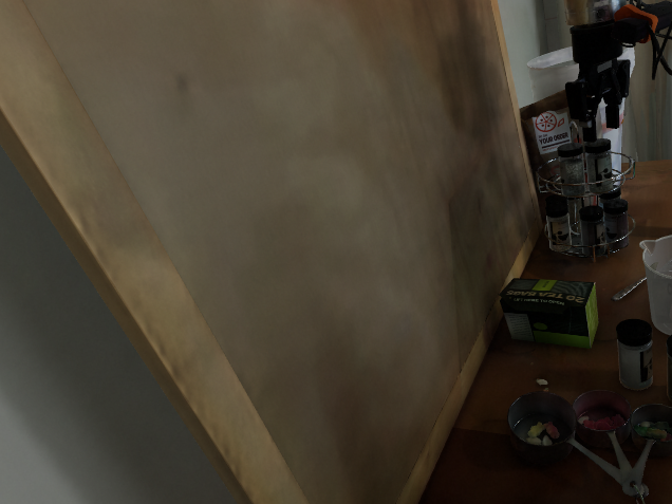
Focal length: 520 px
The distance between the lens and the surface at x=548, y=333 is 77.2cm.
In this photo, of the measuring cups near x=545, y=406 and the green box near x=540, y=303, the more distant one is the green box.
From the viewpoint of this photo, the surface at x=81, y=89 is 34.4cm away.
